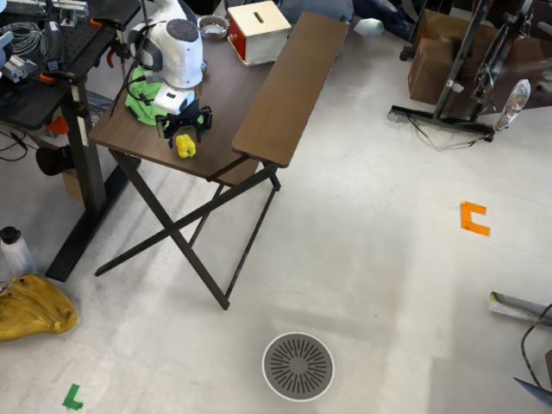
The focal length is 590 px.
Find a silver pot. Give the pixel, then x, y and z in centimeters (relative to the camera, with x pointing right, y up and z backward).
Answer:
(215, 29), at (-19.6, 57.0, -190.2)

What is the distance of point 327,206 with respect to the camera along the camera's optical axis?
2.403 m

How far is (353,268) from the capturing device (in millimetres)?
2232

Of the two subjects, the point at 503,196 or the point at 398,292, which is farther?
the point at 503,196

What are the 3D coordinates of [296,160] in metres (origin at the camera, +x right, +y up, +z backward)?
(0.087, 0.198, -2.540)

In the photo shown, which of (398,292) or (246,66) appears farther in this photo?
(398,292)

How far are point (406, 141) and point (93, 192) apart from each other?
139.6cm

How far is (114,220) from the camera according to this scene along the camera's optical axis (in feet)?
7.383

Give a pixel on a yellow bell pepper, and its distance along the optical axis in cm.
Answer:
[184, 145], 151.5 cm

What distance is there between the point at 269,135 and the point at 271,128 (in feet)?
0.091

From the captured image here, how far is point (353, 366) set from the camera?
1.991 meters

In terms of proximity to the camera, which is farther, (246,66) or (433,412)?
(433,412)

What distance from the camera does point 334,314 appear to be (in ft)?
6.902

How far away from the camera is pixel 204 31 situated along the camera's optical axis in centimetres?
184.2

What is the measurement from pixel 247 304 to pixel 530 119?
1.733m

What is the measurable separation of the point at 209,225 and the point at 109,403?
2.452ft

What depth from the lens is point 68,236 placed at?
2144 millimetres

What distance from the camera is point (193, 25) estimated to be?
4.226 feet

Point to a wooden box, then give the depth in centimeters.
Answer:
(249,37), 172.5 centimeters

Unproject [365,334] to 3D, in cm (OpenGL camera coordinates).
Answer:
(31.2, -44.5, -206.9)
